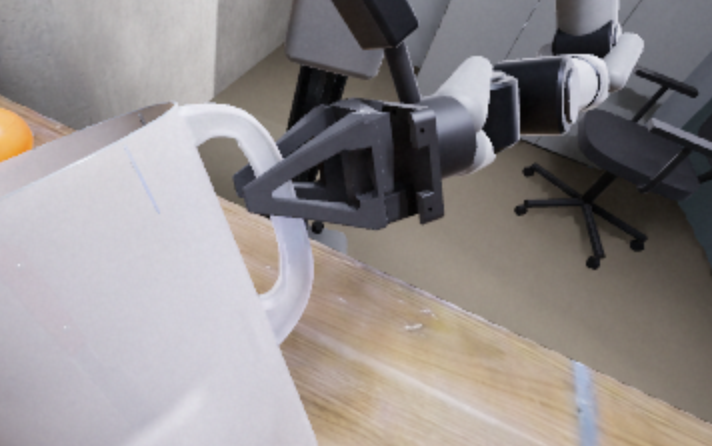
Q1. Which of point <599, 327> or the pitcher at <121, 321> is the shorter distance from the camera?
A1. the pitcher at <121, 321>

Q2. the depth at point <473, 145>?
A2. 262 millimetres

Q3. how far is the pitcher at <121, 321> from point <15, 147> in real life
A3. 405 millimetres

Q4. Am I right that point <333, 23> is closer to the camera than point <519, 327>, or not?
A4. yep

